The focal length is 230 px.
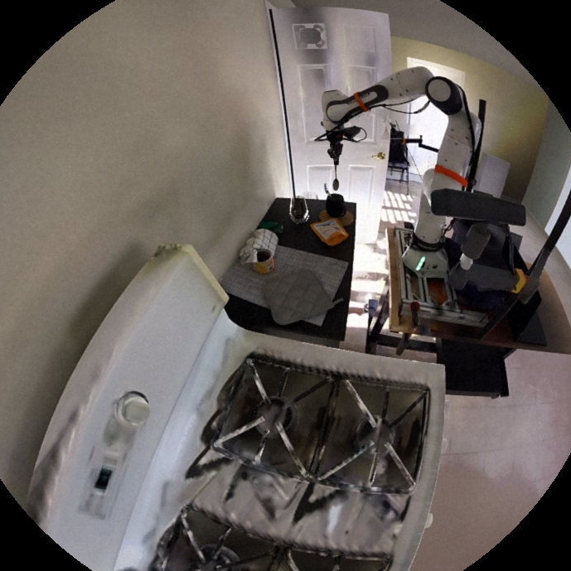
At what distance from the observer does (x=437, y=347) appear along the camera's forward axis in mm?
1224

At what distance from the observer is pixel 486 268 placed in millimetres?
255

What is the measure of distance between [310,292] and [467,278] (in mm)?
595

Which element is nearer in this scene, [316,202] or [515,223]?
[515,223]

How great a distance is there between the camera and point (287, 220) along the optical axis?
1.187 m

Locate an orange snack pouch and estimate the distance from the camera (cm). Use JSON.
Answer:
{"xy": [335, 234], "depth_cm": 99.1}

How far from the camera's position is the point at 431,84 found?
368mm

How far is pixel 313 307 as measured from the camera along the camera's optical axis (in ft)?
2.591

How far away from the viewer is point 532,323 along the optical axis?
59.2 centimetres

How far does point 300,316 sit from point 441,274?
0.604 meters

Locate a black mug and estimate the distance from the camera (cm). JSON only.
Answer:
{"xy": [339, 210], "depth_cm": 109.4}

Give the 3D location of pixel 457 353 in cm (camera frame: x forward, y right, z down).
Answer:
(110.3, 107.0, 40.7)

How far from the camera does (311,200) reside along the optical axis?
1316mm

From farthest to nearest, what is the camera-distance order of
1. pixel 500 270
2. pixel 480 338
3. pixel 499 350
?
pixel 499 350, pixel 480 338, pixel 500 270

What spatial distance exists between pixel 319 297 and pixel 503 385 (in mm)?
1494

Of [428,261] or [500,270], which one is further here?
[428,261]

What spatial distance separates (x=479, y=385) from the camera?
3.071 ft

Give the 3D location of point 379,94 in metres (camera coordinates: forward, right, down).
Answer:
(0.514, 0.306, -0.612)

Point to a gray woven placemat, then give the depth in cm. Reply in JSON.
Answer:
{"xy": [245, 281], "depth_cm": 91.6}

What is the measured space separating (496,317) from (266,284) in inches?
33.77

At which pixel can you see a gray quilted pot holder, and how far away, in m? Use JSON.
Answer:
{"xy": [283, 300], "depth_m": 0.821}

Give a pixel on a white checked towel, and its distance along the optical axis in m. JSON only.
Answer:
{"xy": [254, 240], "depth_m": 0.952}
